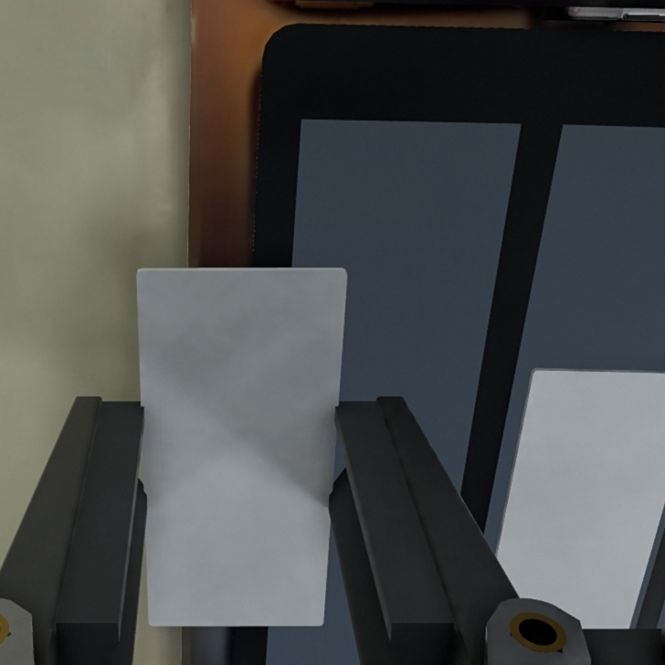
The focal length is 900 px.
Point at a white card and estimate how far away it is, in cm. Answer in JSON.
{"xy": [227, 512], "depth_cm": 16.5}
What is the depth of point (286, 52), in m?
0.160
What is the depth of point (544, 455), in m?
0.190
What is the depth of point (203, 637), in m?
0.216
